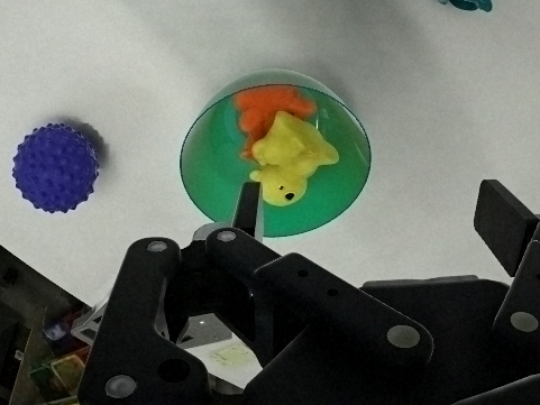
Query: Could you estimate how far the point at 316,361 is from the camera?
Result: approximately 3.0 inches
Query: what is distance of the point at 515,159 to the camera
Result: approximately 17.6 inches
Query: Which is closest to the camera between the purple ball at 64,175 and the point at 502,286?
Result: the point at 502,286
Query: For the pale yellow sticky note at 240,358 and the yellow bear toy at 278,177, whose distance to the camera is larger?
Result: the pale yellow sticky note
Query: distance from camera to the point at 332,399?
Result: approximately 2.7 inches
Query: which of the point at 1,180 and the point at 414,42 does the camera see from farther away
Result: the point at 1,180
